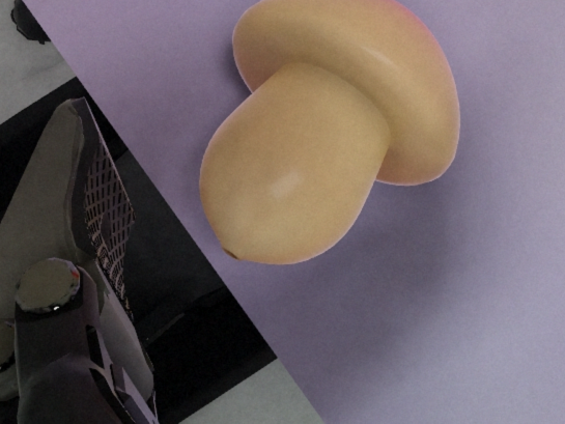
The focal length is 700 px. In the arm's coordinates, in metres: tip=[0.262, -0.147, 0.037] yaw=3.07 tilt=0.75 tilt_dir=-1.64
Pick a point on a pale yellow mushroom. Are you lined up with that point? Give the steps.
Pale yellow mushroom: pixel (387, 105)
Where the gripper would land if it went straight down: (364, 74)
Offset right in the picture ≈ 0.006 m
Offset up in the picture ≈ -0.008 m
Picture right, in the arm's axes = (cos(yaw), sin(yaw)) = (cos(3.07), sin(3.07)) = (-0.997, 0.072)
Picture up, in the arm's axes = (-sin(yaw), cos(yaw)) = (-0.072, -0.997)
Move = offset right × picture right + offset up × picture up = 0.006 × (-0.997, 0.072) + (-0.008) × (-0.072, -0.997) = (-0.005, 0.008) m
New position = tip + move = (0.262, -0.147) + (-0.005, 0.008) = (0.257, -0.139) m
Distance to move = √((-0.005)² + 0.008²) = 0.009 m
Lined up (within 0.02 m)? 0.009 < 0.02, so yes
